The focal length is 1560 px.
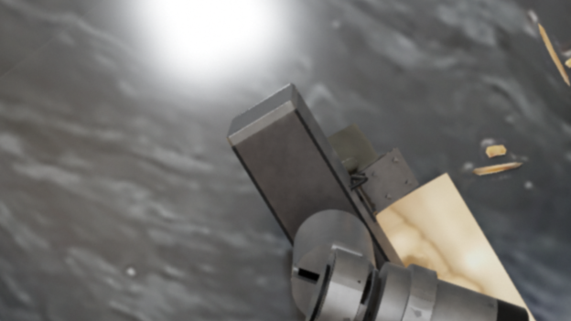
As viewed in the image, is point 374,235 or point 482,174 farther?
point 482,174

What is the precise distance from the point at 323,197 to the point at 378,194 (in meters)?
0.075

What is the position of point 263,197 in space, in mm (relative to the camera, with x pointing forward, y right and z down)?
(873, -12, 21)

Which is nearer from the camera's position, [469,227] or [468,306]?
[468,306]

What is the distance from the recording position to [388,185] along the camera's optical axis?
0.941 m

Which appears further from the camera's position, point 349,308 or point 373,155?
point 373,155

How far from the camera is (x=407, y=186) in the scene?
94.5 centimetres

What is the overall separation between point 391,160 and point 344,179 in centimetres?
5.6

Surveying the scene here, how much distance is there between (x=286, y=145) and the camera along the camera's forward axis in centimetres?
86.7

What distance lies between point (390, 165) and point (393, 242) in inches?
7.02

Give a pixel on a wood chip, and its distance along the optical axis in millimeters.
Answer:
(480, 172), 1145 millimeters

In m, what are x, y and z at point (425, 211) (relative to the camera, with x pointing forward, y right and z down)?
(1.122, 0.101, 0.037)

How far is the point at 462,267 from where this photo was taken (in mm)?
1114

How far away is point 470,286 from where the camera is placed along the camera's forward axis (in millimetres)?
1105

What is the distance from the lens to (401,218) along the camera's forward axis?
43.95 inches

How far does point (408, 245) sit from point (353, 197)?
0.763 ft

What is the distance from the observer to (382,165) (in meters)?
0.941

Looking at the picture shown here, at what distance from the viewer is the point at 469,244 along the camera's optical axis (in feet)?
3.669
